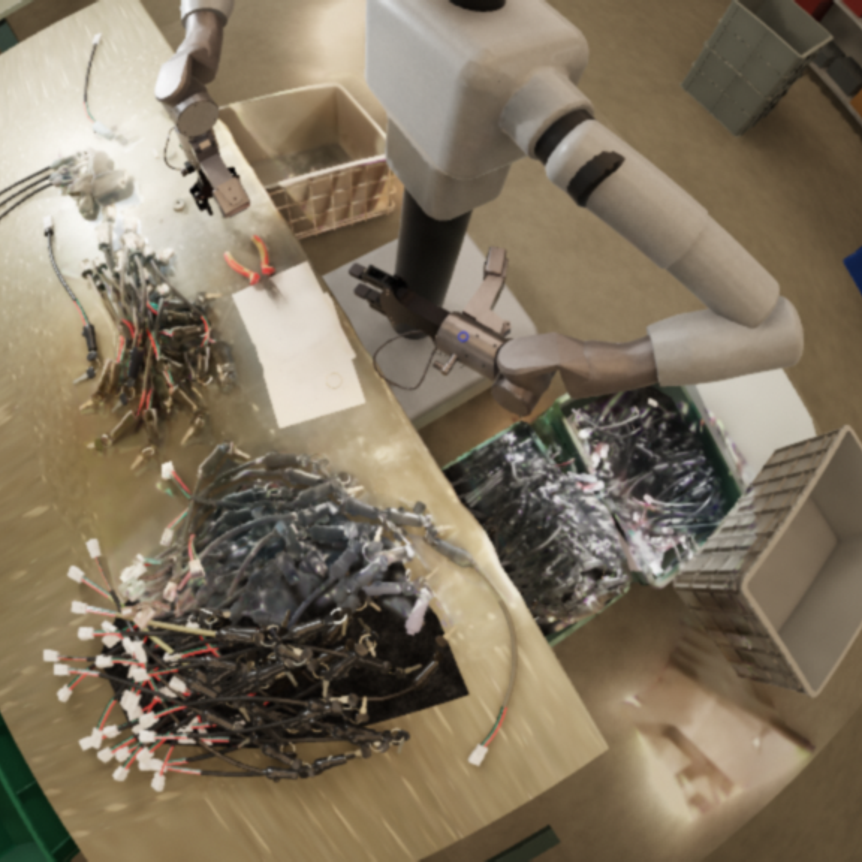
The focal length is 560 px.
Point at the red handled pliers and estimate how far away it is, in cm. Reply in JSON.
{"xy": [264, 250], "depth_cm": 95.0}
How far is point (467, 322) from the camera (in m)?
0.690
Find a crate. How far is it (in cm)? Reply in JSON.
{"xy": [823, 505], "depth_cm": 127.2}
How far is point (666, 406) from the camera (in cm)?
148.8
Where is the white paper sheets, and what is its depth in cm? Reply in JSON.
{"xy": [310, 350], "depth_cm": 92.4}
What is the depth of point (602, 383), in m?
0.625
